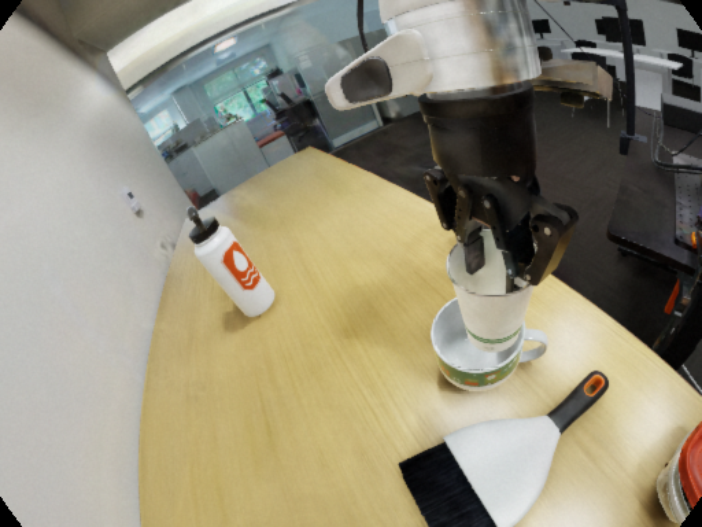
The estimated depth of the white bottle at <236, 264> from the camera is 55.8 centimetres.
Measured in 3D, the distance from the surface at <498, 411> to the white bottle at <236, 264> is 52.7 centimetres.
Of the surface at <510, 524> and the surface at <498, 411>, the more distant from the viewpoint is the surface at <498, 411>.
Measured from the camera, the surface at <428, 37> is 10.7 centimetres away.
Of the surface at <431, 509> and the surface at <295, 449>, the one farther from the camera is the surface at <295, 449>.
